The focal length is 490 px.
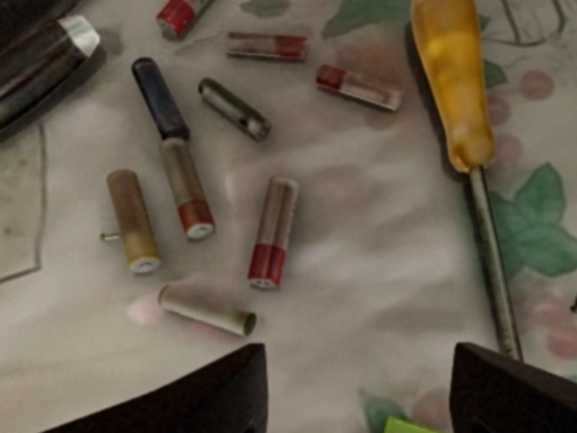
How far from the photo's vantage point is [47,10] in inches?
12.01

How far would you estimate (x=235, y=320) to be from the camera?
0.671 ft

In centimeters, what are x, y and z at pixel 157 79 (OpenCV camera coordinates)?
(-6.3, -6.7, 26.4)

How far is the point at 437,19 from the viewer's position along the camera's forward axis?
225mm

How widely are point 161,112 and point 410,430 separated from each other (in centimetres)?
18.5

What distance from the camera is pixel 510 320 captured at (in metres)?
0.183

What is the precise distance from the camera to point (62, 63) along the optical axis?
0.897ft

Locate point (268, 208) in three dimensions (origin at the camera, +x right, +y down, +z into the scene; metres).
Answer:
(-0.007, -0.003, 0.220)

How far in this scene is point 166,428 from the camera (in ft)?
0.137

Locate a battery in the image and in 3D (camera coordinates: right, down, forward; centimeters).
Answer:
[146,246], at (-6.2, 1.5, 22.5)

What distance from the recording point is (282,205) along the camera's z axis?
0.719 ft

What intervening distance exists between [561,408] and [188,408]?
0.037m

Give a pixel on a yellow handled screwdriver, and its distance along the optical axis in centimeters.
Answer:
[441, 37], 22.3 centimeters

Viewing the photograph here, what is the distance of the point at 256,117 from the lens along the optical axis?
24.5cm
